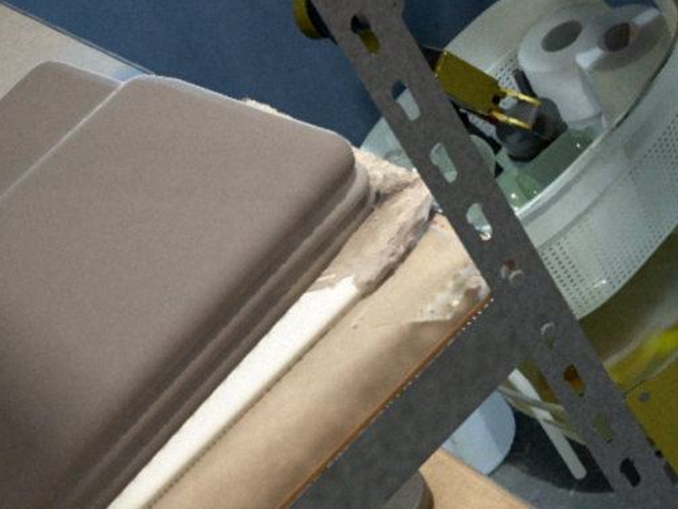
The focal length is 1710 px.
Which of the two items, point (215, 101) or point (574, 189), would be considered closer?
point (215, 101)

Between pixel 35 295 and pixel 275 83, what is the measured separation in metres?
1.18

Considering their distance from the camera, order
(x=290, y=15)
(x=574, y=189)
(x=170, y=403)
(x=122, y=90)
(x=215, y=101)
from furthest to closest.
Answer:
1. (x=290, y=15)
2. (x=574, y=189)
3. (x=122, y=90)
4. (x=215, y=101)
5. (x=170, y=403)

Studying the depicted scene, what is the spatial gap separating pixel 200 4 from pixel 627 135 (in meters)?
0.54

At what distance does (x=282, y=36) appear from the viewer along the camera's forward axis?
6.898 feet

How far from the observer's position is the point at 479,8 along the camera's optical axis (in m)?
2.28

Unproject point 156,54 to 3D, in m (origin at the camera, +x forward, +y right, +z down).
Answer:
(2.006, -0.215, -0.236)

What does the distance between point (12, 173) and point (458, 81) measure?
84.0cm

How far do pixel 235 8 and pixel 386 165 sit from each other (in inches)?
43.95

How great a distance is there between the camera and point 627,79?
190.3cm

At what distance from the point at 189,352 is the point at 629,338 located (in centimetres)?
122.6

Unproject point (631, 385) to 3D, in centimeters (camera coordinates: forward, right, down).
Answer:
(199.8, 34.2, 15.3)

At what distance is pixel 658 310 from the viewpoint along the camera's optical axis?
2.05 metres

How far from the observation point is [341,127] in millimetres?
2200

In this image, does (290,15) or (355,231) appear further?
(290,15)

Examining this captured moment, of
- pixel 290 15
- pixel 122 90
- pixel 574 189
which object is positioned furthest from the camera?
pixel 290 15

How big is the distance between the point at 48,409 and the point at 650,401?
1.01m

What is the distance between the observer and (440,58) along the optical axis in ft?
6.07

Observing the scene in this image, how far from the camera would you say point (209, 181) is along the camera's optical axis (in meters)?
0.96

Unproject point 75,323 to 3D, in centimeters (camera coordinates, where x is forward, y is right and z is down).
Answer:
(92.4, -14.3, 3.7)

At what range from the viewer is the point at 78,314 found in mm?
929

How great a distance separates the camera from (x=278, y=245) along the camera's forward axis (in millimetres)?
911

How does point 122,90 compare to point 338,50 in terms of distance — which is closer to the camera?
point 122,90
